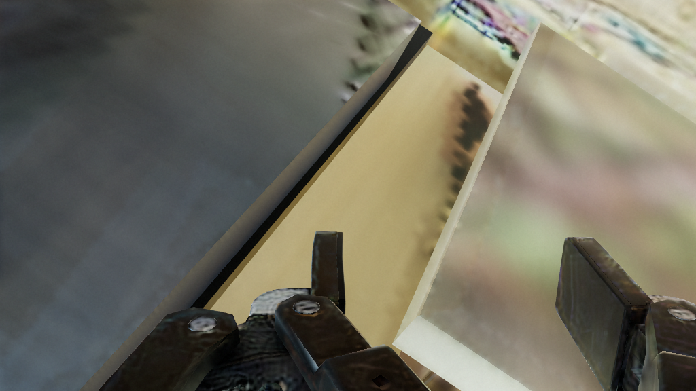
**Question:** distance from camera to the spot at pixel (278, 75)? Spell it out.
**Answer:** Three hundred ten millimetres

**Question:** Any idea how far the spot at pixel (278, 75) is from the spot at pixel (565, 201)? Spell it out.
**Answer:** One hundred forty-five millimetres

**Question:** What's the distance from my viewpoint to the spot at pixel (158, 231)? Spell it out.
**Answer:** Two hundred fourteen millimetres

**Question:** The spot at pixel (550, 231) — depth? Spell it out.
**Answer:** Two hundred thirty-four millimetres

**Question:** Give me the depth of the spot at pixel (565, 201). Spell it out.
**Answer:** Two hundred fifty-five millimetres

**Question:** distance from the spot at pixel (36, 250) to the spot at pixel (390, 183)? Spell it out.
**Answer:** One hundred seventy millimetres

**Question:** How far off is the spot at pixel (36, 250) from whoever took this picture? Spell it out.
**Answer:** One hundred ninety millimetres

